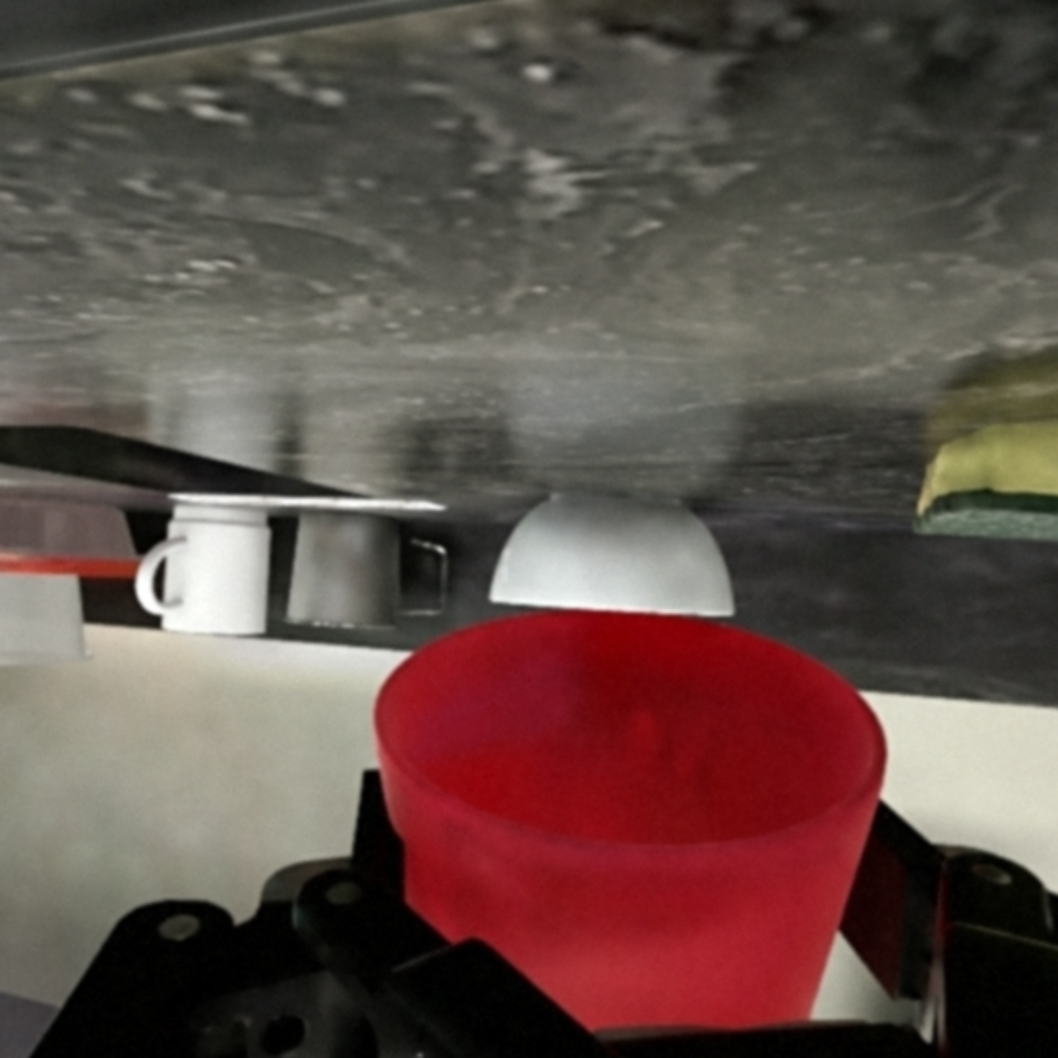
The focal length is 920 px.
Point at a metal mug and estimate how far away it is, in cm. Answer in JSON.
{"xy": [333, 579], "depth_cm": 63.4}
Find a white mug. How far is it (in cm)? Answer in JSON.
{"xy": [236, 575], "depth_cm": 67.4}
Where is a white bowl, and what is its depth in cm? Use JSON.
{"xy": [565, 571], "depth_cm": 39.8}
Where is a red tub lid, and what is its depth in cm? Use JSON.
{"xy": [20, 561], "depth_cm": 65.9}
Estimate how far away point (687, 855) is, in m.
0.106
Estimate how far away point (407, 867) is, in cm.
13.3
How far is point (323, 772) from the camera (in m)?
0.762
